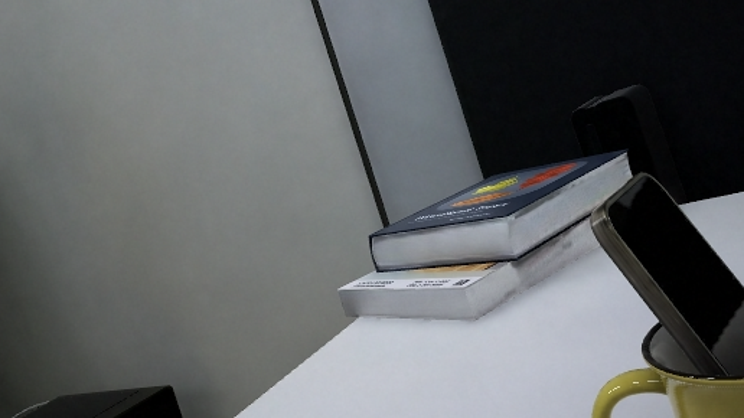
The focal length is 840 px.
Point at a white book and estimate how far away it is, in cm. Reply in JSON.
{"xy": [475, 284], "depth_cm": 76.6}
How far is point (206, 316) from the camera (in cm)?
190.6
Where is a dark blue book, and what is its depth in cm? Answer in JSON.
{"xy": [529, 203], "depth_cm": 81.4}
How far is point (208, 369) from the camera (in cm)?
193.9
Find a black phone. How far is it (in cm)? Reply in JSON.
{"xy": [649, 257], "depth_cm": 32.4}
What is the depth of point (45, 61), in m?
2.026
